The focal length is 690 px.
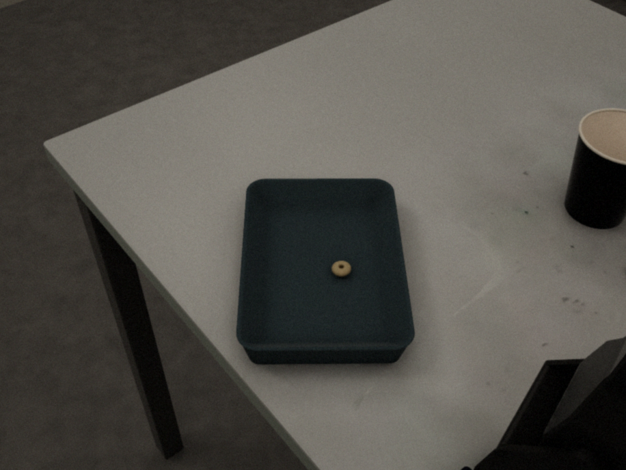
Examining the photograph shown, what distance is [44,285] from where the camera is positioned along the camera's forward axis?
62.71 inches

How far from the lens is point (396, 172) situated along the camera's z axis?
771 mm

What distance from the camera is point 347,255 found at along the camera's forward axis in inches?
26.37

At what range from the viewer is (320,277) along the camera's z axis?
650 mm

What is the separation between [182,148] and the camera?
0.796 metres

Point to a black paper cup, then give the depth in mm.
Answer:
[616, 170], 648 mm

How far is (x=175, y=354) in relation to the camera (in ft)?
4.811

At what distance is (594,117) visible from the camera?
2.278ft

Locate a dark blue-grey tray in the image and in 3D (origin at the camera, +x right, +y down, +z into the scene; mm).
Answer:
[340, 223], at (28, -12, 700)

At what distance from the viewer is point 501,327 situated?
62.5cm

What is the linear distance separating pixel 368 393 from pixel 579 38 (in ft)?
2.175

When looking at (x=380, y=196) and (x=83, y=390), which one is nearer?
(x=380, y=196)

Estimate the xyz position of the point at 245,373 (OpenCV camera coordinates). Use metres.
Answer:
(-0.058, 0.118, 0.588)

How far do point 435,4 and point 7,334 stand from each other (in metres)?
1.117

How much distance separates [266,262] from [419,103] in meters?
0.332

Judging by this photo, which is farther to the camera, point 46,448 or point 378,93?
point 46,448

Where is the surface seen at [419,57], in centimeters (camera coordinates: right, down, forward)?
(14.4, -24.1, 93.6)

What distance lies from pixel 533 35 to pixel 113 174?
24.30 inches

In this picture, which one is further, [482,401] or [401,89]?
[401,89]
